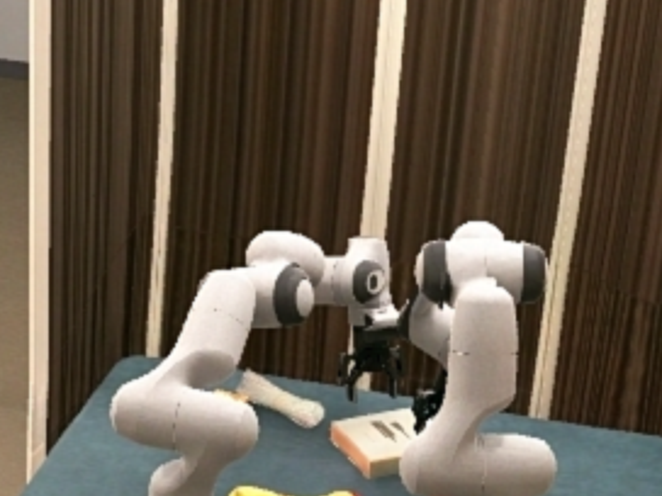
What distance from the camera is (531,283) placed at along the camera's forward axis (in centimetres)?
314.7

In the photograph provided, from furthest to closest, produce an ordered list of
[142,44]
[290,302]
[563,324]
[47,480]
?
[563,324], [142,44], [47,480], [290,302]

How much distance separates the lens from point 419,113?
4.20 meters

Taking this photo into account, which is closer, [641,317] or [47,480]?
[47,480]

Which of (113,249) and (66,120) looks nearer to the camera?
(66,120)

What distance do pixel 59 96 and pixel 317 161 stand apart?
2.197 ft

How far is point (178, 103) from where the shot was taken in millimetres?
4236

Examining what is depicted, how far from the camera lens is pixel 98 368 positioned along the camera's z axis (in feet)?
13.90

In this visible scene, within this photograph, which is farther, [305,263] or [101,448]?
[101,448]

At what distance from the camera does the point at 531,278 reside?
10.317 ft

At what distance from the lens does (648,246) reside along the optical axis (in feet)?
13.80

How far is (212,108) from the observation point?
423.6cm

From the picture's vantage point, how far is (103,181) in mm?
4059

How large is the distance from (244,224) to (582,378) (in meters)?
0.89

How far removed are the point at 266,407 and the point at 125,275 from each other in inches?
18.79

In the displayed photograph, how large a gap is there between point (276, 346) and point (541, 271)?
1351mm

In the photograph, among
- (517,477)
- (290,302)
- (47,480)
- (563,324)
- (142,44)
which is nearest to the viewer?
(517,477)

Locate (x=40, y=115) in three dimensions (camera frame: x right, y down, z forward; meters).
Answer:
(-0.579, -0.264, 3.776)

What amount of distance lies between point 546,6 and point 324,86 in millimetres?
522

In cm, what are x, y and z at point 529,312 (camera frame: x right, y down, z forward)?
(47.1, 15.4, 454.1)

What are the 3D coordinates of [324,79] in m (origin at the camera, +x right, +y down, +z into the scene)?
(-0.014, -0.366, 4.145)

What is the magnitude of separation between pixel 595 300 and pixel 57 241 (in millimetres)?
1287

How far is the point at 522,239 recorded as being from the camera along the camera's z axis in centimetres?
444.7
